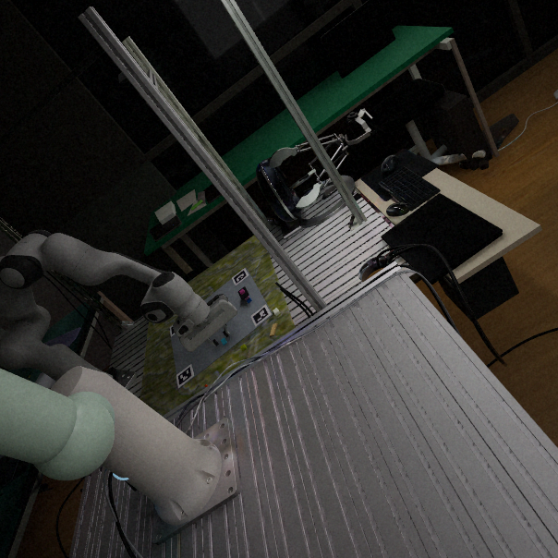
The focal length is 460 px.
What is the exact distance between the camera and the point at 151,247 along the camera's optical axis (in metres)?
2.609

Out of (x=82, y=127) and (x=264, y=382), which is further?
(x=82, y=127)

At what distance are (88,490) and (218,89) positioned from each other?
2.407 metres

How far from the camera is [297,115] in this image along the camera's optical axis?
4.412 feet

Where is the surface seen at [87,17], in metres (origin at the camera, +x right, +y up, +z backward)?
(-0.349, 0.477, -0.836)

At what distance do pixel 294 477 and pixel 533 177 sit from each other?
6.952 ft

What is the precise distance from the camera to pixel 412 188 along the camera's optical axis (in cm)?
147.5

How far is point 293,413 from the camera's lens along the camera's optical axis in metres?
1.034

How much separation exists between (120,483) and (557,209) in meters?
2.093

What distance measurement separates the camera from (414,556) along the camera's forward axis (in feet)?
2.278

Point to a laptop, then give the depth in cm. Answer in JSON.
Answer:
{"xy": [465, 232], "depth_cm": 118.9}

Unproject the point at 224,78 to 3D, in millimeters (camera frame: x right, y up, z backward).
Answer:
(-338, 1248, -2874)

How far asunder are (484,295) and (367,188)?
0.650 m

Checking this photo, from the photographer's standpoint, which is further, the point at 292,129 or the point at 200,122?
the point at 200,122

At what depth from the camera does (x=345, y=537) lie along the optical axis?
76.4 centimetres

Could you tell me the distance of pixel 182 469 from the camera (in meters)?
0.953

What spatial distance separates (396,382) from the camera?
91.9 cm

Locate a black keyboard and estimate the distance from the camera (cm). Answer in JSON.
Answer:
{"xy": [404, 188], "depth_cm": 150.5}

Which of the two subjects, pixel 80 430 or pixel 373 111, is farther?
pixel 373 111
